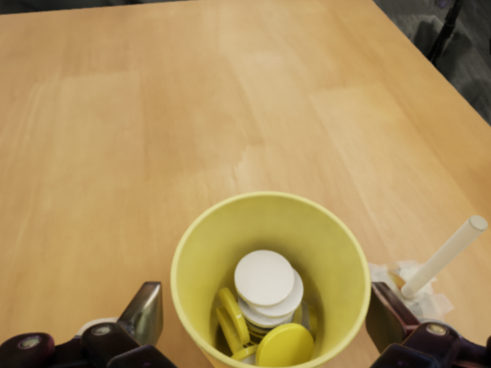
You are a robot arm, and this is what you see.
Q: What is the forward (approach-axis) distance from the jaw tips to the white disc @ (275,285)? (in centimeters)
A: 0.6 cm
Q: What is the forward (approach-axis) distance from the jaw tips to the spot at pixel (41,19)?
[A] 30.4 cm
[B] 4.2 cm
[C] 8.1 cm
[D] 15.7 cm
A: A
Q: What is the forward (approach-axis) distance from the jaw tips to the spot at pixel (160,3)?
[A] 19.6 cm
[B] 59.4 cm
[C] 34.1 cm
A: C
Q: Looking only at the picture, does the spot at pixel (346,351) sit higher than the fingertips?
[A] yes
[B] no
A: B
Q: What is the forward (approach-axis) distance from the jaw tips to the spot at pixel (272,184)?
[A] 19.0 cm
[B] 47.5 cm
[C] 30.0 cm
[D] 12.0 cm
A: D
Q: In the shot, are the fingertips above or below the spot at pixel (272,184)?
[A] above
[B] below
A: B
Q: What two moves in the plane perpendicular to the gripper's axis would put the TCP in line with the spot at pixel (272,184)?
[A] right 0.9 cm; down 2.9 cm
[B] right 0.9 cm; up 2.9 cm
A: B
